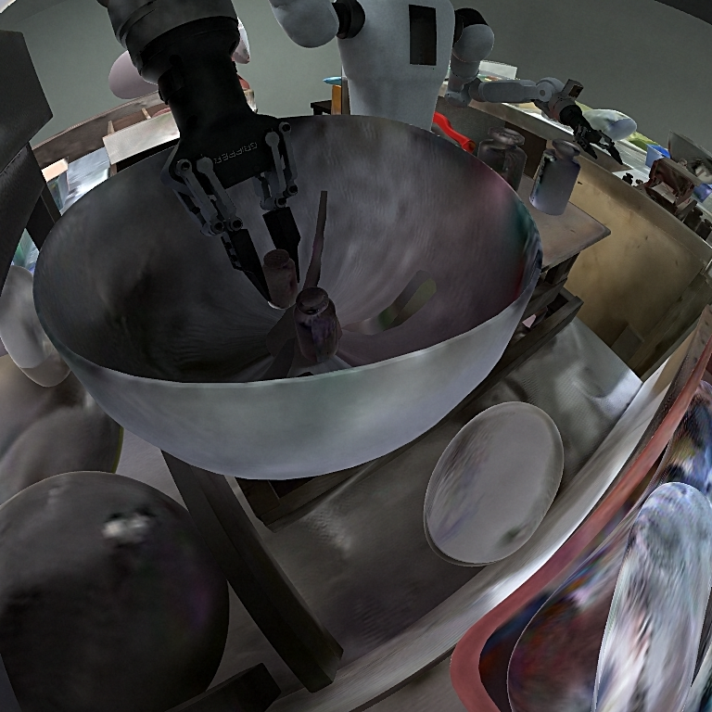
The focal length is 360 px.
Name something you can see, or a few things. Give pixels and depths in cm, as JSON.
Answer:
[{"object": "small round-topped cylinder", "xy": [278, 265], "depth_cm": 23.8}, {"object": "grey disc", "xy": [502, 442], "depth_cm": 25.0}]

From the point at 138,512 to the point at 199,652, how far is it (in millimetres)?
122

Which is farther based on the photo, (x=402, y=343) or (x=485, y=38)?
(x=485, y=38)

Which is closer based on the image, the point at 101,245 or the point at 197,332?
the point at 101,245

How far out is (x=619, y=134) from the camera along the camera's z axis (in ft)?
3.761

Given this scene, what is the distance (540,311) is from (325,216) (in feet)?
1.094

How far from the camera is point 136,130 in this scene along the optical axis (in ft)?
2.925

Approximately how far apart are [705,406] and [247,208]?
440 millimetres

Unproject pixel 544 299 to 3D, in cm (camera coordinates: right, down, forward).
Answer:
(25.2, -7.5, 42.6)

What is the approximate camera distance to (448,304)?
0.729 ft

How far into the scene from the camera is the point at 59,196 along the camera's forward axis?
725 millimetres

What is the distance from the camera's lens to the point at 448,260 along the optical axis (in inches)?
8.80

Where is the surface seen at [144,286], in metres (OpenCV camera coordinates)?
(-0.154, -0.051, 0.223)

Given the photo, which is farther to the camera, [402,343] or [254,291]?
[254,291]

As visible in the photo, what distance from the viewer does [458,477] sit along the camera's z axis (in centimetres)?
24.9

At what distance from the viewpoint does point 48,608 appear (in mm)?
149

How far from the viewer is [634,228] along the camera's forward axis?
815mm

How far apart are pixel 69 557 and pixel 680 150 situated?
186.7 centimetres
